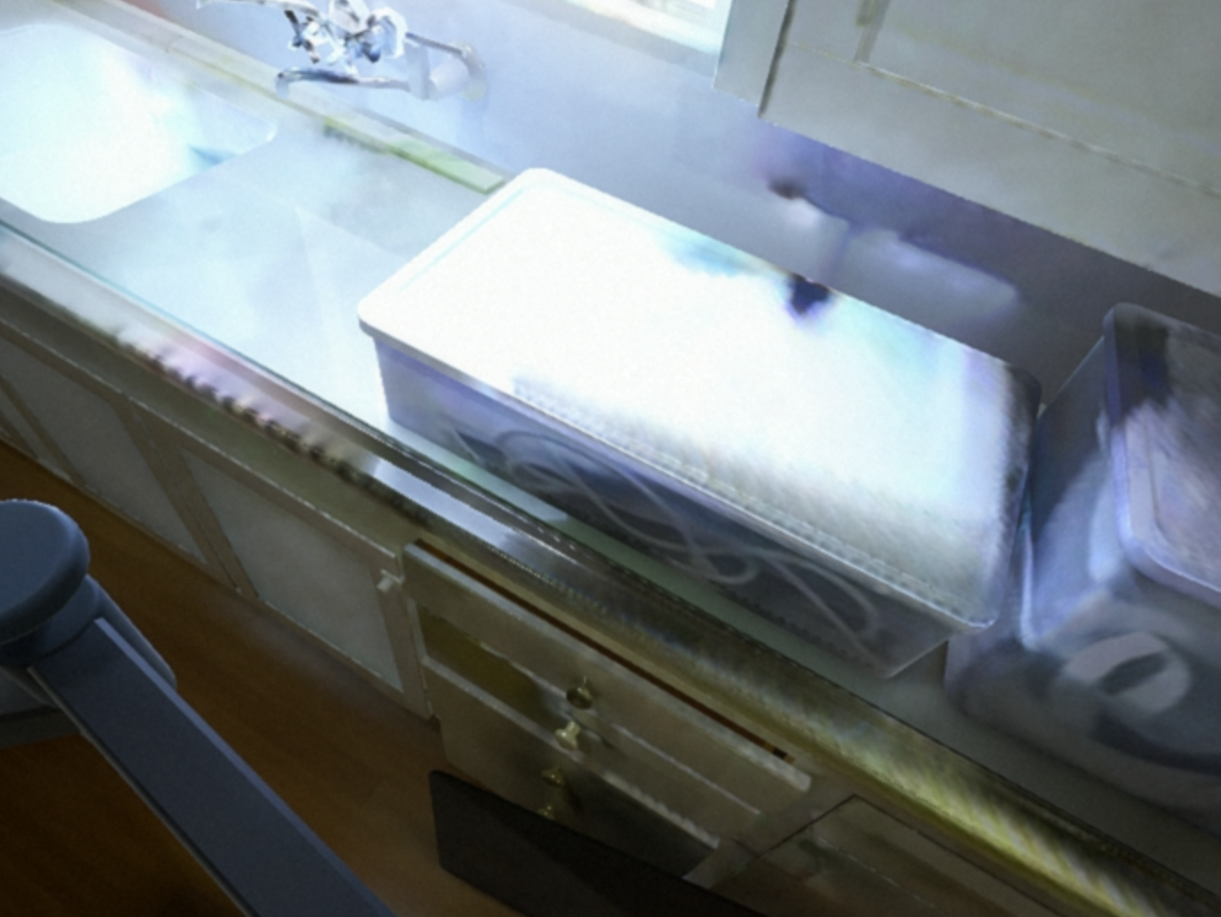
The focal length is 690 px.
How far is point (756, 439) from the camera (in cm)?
57.8
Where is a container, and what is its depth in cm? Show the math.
Position in the image: (754, 374)
Edges: (451, 228), (1019, 516)
Size in the image = sqrt((1019 - 451)^2 + (516 - 228)^2) = 637 px
Real size: about 57.7 cm
Depth = focal length * real size / size in the image = 690 * 57.7 / 637 = 62.5 cm
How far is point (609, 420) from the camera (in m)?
0.57
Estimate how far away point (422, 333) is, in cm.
60.3
